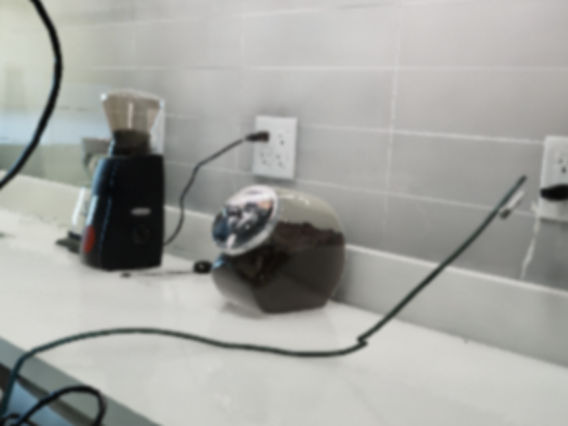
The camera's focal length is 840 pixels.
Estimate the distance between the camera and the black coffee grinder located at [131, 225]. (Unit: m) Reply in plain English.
Close to 1.65 meters.

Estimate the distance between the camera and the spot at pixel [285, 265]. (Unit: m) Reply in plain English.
Close to 1.35 meters.

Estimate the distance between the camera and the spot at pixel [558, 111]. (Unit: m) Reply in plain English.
Close to 1.18 meters.

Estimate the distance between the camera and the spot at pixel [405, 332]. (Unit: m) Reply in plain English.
Close to 1.31 meters.

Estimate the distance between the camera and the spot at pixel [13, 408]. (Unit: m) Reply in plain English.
Close to 1.11 meters.

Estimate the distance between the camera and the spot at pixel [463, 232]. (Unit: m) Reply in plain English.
Close to 1.31 meters.

